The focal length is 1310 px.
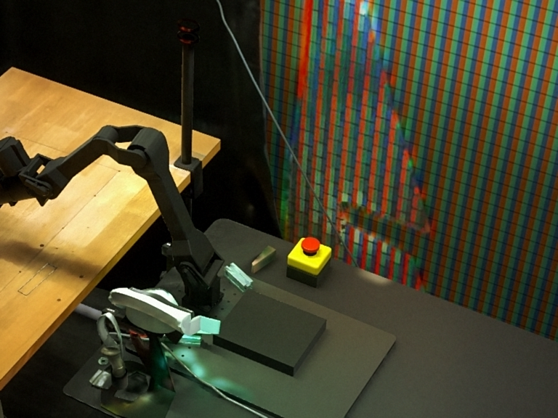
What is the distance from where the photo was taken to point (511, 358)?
264.1cm

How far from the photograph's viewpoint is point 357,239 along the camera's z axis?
3442mm

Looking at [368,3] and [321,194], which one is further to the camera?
[321,194]

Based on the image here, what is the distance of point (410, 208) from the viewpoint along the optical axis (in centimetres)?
329.9

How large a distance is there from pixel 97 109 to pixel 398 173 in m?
0.76

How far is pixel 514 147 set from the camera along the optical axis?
10.007 ft

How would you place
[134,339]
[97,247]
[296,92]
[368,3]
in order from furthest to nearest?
[296,92]
[368,3]
[97,247]
[134,339]

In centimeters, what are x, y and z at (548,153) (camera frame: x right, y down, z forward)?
(62.2, -12.8, 301.8)

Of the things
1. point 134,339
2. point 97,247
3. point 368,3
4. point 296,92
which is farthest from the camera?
point 296,92

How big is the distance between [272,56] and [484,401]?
1.08 meters

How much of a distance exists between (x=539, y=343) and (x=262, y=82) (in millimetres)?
879

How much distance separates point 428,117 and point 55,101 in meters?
0.91

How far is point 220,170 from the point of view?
3311 millimetres

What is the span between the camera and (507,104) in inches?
117.73

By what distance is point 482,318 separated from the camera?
272.6 centimetres

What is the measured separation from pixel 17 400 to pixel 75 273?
97.7 centimetres

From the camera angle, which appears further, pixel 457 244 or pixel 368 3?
pixel 457 244

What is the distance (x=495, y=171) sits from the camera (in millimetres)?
3115

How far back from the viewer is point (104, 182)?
297.2 cm

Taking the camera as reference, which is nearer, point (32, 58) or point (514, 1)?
point (514, 1)

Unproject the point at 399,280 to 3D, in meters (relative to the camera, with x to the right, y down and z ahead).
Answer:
(0.320, 0.189, 3.460)

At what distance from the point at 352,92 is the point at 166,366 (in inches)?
38.17

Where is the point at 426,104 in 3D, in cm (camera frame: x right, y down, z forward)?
(34.9, -24.6, 308.9)
